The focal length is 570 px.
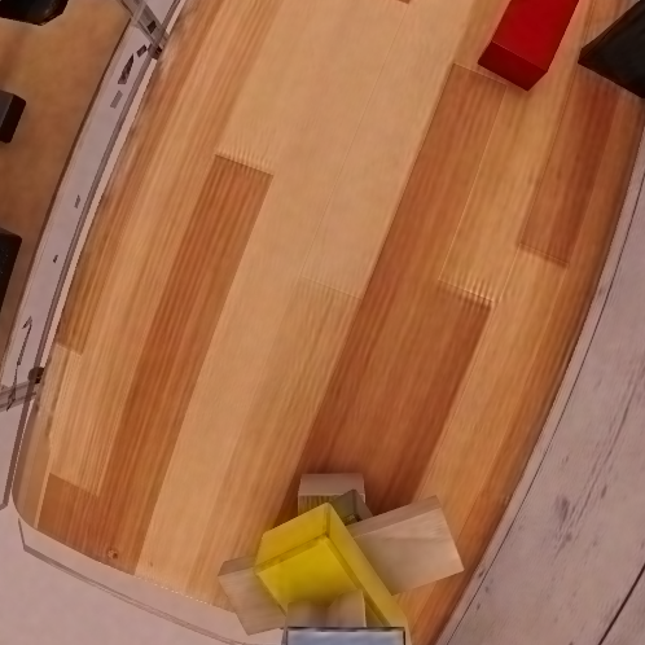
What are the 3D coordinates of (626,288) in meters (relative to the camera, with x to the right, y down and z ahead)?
(0.135, -0.014, 0.231)

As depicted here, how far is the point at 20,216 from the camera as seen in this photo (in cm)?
64.0

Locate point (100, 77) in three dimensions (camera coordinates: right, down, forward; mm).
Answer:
(-276, -295, 623)

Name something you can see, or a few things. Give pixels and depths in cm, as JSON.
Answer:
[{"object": "yellow block", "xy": [292, 574], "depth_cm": 17.2}, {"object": "plain wooden plank", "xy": [411, 558], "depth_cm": 20.1}]

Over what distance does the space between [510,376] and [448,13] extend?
18.4cm

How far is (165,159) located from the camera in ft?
0.869

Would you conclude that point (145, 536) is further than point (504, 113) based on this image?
Yes

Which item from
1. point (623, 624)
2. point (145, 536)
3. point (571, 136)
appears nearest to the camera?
point (623, 624)

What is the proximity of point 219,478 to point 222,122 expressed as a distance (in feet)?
0.571

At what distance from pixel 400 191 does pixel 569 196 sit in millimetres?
84

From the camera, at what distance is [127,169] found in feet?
0.872

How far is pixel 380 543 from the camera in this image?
0.201 m

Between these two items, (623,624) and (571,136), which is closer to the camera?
(623,624)

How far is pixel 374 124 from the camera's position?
26.0 cm

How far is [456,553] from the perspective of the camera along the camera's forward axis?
201mm

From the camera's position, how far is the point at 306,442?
0.895 feet

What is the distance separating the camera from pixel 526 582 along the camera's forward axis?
0.717 ft

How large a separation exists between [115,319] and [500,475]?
0.674 feet
